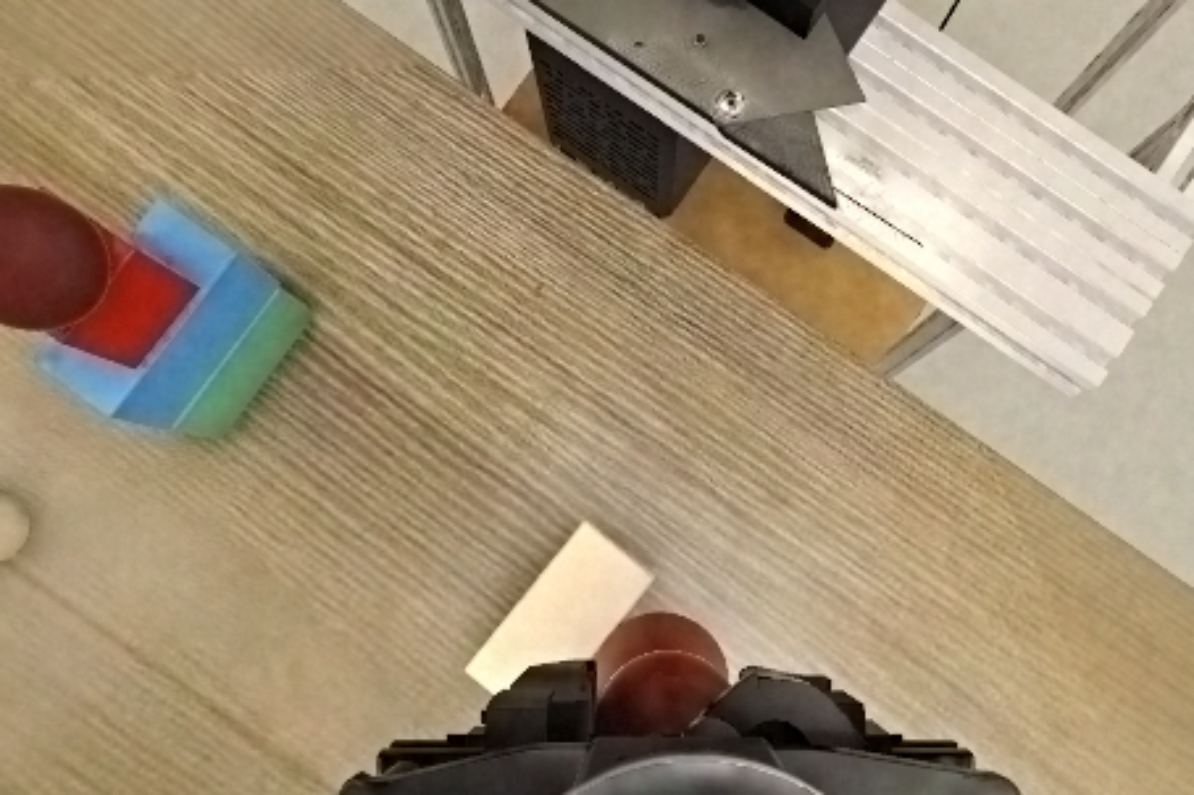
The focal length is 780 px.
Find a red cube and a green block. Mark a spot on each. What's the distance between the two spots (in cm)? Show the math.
Red cube: at (119, 317), depth ≈ 20.3 cm
Green block: at (209, 419), depth ≈ 26.3 cm
Offset in the image plane ≈ 2.3 cm
Depth offset = 26.3 − 20.3 = 6.0 cm
Total distance = √(offset in the image plane² + depth offset²) = √(2.3² + 6.0²) = 6.4 cm
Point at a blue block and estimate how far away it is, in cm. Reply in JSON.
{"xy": [143, 396], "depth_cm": 22.7}
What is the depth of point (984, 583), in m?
0.280
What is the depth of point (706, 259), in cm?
28.5
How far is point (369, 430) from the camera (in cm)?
28.0
